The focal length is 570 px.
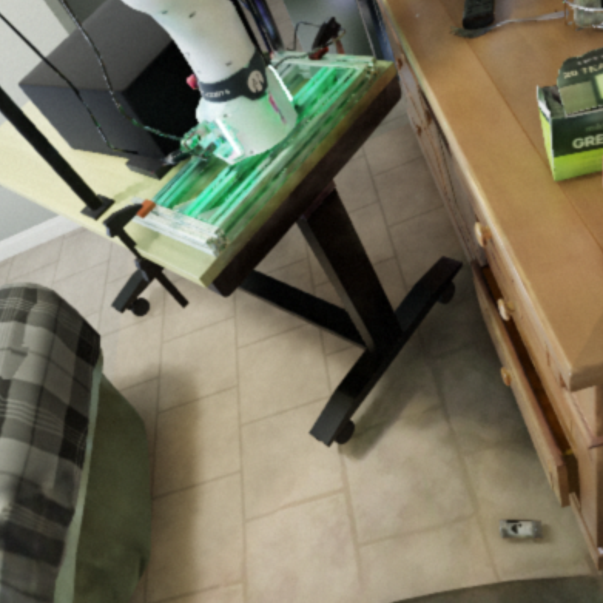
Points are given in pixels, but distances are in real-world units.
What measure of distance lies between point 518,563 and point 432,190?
1.300 metres

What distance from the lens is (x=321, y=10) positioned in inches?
90.72

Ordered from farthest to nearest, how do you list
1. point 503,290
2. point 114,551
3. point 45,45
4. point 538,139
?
1. point 45,45
2. point 114,551
3. point 503,290
4. point 538,139

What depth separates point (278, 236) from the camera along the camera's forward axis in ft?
3.670

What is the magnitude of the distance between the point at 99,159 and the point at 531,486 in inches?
51.18

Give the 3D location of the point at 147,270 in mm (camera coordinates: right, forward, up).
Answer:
(-306, 1173, 58)

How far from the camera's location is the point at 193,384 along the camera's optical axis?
1.955 meters

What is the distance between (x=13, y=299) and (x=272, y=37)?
35.28 inches

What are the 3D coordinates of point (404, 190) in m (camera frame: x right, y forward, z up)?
(0.389, 2.134, 0.405)

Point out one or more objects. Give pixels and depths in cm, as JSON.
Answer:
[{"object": "black handset", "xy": [474, 5], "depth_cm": 94.1}, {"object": "green tea box", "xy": [576, 136], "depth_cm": 62.8}]

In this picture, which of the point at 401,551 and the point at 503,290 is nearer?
the point at 503,290

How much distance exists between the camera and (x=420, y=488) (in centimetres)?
141.7

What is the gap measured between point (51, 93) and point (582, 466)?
1.323 m

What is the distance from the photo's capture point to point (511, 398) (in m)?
1.466

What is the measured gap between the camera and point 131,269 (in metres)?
2.522

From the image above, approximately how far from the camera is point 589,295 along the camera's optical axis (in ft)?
1.852

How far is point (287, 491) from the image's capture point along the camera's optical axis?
1.562 metres

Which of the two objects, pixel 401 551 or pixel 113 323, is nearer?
pixel 401 551
